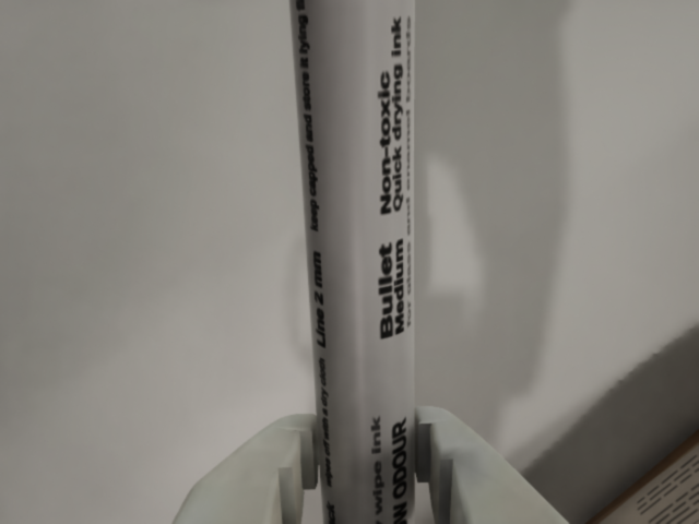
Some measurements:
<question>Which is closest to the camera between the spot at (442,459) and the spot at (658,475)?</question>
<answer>spot at (442,459)</answer>
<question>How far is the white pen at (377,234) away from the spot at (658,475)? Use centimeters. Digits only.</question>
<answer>16.2</answer>
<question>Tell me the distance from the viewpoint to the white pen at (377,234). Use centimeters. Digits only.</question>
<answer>8.7</answer>
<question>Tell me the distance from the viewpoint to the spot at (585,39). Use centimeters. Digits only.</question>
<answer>17.7</answer>
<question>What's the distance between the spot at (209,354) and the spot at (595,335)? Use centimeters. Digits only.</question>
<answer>11.3</answer>
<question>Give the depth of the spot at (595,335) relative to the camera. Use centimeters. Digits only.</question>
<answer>19.9</answer>
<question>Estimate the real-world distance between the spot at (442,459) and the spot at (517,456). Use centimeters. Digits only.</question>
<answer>12.7</answer>
